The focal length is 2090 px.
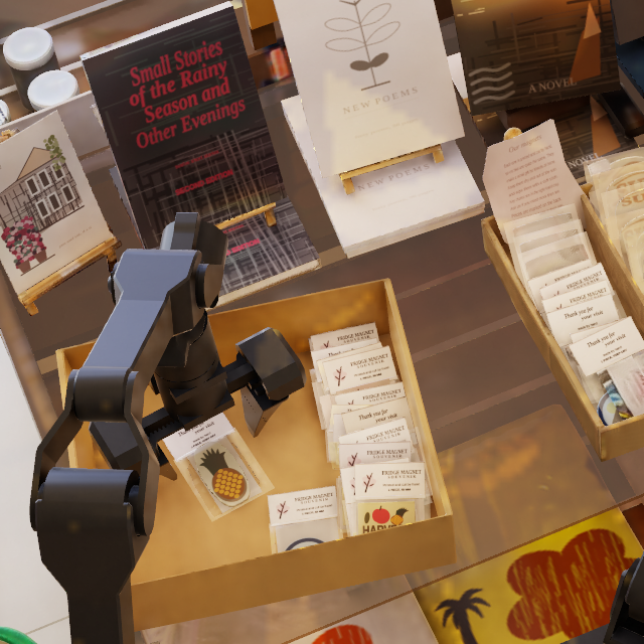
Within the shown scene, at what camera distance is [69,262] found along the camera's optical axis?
79.03 inches

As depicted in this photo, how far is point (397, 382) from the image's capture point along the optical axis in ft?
6.199

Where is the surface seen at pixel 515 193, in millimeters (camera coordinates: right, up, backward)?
(180, 119, -1942)

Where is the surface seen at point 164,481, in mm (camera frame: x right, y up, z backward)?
(-141, -143, -1882)

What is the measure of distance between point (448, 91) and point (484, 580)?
1.626 ft

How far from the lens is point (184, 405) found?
176.3 centimetres

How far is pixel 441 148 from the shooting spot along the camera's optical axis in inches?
79.70

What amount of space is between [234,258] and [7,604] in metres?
0.949

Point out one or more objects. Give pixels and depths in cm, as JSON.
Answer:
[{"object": "house drawing booklet", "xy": [42, 233], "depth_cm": 197.6}, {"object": "open rectangular box", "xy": [626, 431], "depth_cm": 181.5}, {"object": "magnet packet", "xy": [332, 339], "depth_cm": 192.7}]

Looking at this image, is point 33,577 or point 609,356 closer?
point 609,356

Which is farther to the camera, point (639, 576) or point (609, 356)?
point (609, 356)

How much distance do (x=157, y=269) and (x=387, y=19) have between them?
1.394 ft

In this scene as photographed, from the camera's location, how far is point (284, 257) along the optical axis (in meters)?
2.001

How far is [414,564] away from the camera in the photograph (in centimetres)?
178.8

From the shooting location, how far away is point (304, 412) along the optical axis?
1.908 meters

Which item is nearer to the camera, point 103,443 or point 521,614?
point 103,443

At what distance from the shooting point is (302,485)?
73.31 inches

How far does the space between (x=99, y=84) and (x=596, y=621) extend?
0.718 m
